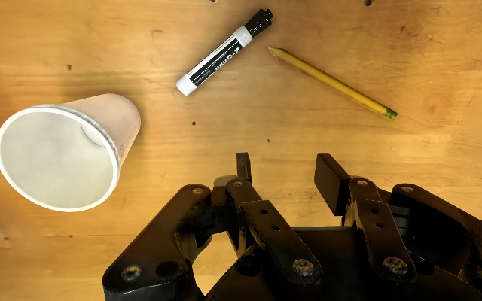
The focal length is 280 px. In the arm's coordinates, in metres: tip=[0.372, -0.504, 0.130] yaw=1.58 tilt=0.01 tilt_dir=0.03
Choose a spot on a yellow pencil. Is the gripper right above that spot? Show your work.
Yellow pencil: at (385, 114)
Going straight down, the gripper lands at: (256, 103)
Gap right in the picture ≈ 0.154 m
Gap up in the picture ≈ -0.009 m
Picture right, in the arm's axes = (cos(yaw), sin(yaw)) = (cos(1.58), sin(1.58)) = (-0.009, 1.000)
Picture up, in the arm's axes = (-sin(yaw), cos(yaw)) = (-1.000, -0.009)
Move = gap right · picture right + gap up · picture up = 0.154 · (-0.009, 1.000) + (-0.009) · (-1.000, -0.009) = (0.008, 0.154) m
Target = tip + move = (0.372, -0.504) + (0.008, 0.154) = (0.380, -0.350) m
Distance to move = √(0.008² + 0.154²) = 0.154 m
Lined up (within 0.02 m)? 0.154 ≥ 0.02, so no
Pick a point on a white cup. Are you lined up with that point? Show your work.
White cup: at (83, 169)
Going straight down, the gripper lands at: (256, 103)
Gap right in the picture ≈ -0.176 m
Gap up in the picture ≈ -0.053 m
Picture right, in the arm's axes = (cos(yaw), sin(yaw)) = (cos(1.58), sin(1.58)) = (-0.009, 1.000)
Picture up, in the arm's axes = (-sin(yaw), cos(yaw)) = (-1.000, -0.009)
Move = gap right · picture right + gap up · picture up = -0.176 · (-0.009, 1.000) + (-0.053) · (-1.000, -0.009) = (0.055, -0.176) m
Target = tip + move = (0.372, -0.504) + (0.055, -0.176) = (0.427, -0.680) m
Distance to move = √(0.055² + (-0.176)²) = 0.184 m
Lined up (within 0.02 m)? 0.184 ≥ 0.02, so no
